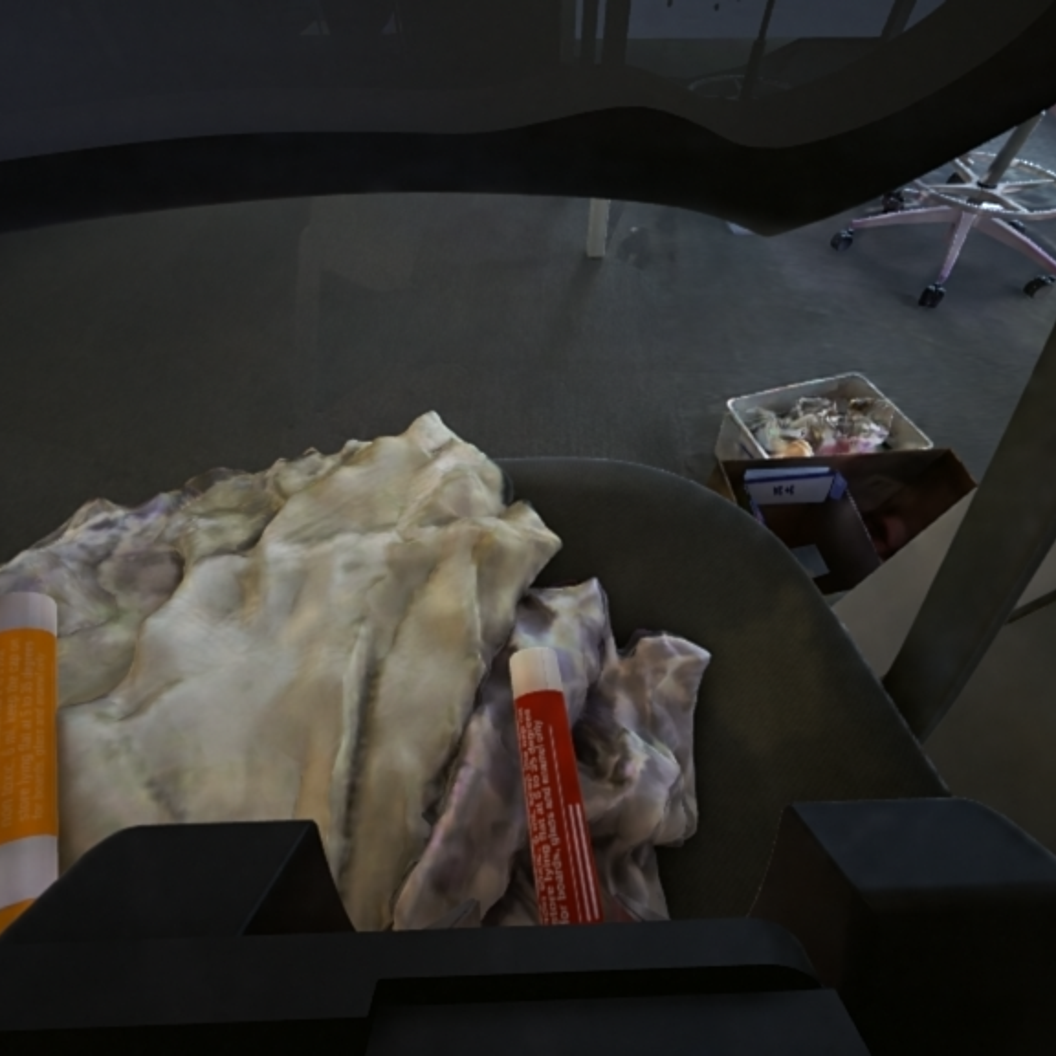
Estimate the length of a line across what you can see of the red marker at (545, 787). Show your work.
True size ≈ 1.6 cm
Edges: (524, 791), (578, 782)
Size in the image = sqrt((578 - 524)^2 + (791 - 782)^2) = 55 px
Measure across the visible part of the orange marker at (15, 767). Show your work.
True size ≈ 8.9 cm
Edges: (2, 909), (32, 592)
Size in the image = sqrt((32 - 2)^2 + (909 - 592)^2) = 318 px
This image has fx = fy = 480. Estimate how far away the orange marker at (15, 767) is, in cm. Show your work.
Distance from the camera = focal length * true size / size in the image = 480 * 8.9 / 318 = 13.4 cm
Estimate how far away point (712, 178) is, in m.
0.17
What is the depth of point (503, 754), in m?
0.17
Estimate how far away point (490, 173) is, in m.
0.19
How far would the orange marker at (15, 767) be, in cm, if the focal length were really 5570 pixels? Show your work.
Distance from the camera = focal length * true size / size in the image = 5570 * 8.9 / 318 = 155.9 cm
